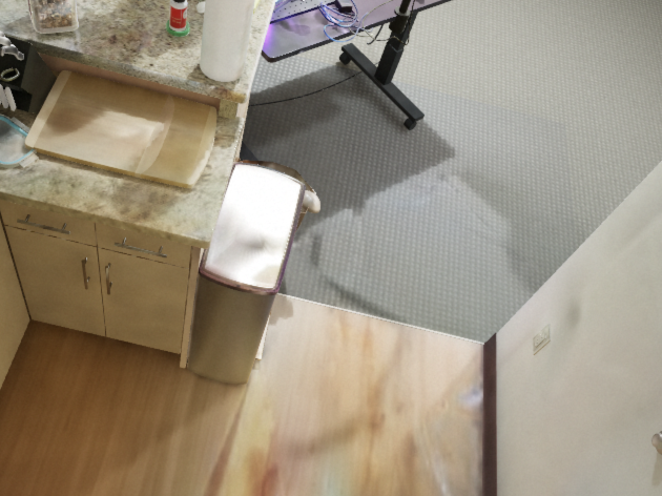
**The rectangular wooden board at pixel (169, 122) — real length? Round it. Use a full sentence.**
Measured end to end, the rectangular wooden board at pixel (169, 122) is approximately 0.5 m.

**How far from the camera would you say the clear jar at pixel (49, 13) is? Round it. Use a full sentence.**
Along the camera's viewing axis, the clear jar at pixel (49, 13) is 1.8 m out.

